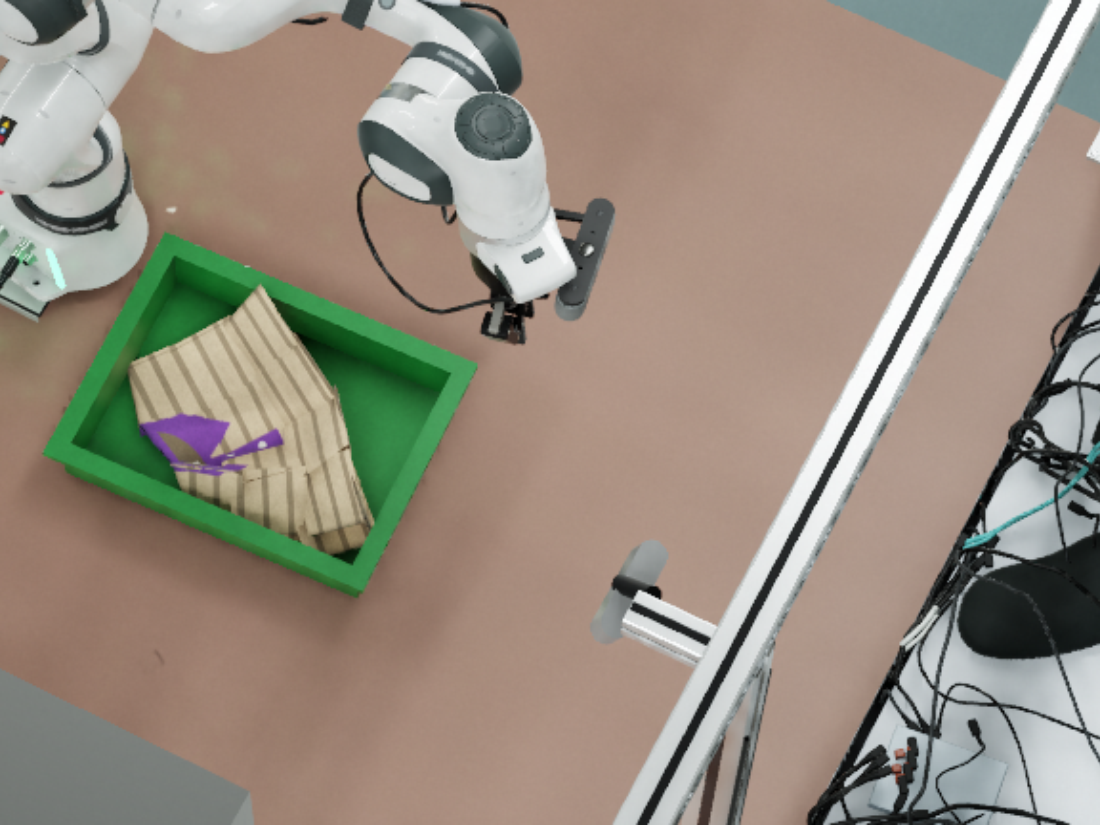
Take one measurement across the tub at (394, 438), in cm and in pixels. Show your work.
Physical size: about 37.3 cm
Edges: (103, 345), (419, 482)
Size in pixels = sqrt((419 - 103)^2 + (482 - 345)^2) = 344 px
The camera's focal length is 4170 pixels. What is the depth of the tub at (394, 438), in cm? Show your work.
Distance from the camera = focal length * physical size / size in pixels = 4170 * 37.3 / 344 = 452.2 cm
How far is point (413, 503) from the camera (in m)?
4.47
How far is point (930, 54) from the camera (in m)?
4.72
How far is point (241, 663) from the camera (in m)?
4.38
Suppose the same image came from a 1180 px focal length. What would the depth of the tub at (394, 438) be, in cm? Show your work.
Distance from the camera = focal length * physical size / size in pixels = 1180 * 37.3 / 344 = 127.9 cm
